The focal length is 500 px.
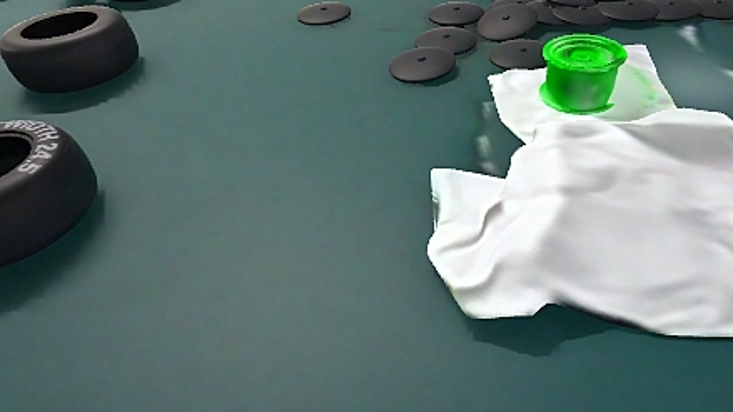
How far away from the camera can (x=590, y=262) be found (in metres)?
0.11

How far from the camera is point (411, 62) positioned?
0.674 ft

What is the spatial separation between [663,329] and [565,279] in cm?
2.3

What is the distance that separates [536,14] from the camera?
22.0 cm

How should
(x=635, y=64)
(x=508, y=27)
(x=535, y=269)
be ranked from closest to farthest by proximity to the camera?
(x=535, y=269) < (x=635, y=64) < (x=508, y=27)

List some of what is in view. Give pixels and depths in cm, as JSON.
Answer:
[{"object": "white cloth", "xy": [585, 237], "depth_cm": 11.4}]

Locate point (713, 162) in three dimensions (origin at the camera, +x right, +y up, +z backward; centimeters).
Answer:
(10.6, 1.3, -13.8)

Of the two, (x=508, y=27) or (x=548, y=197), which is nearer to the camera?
(x=548, y=197)

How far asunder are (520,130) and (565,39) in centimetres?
3.7

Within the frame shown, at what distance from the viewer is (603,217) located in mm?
117

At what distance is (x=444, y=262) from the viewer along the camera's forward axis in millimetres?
122

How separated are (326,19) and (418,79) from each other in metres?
0.08

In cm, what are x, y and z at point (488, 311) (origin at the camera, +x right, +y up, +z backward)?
(2.8, -2.3, -10.8)

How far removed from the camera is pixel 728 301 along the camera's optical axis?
0.343ft

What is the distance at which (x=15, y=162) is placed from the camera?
0.591 ft

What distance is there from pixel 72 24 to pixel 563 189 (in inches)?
9.45

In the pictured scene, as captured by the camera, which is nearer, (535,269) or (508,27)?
(535,269)

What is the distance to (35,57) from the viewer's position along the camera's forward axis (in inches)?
8.52
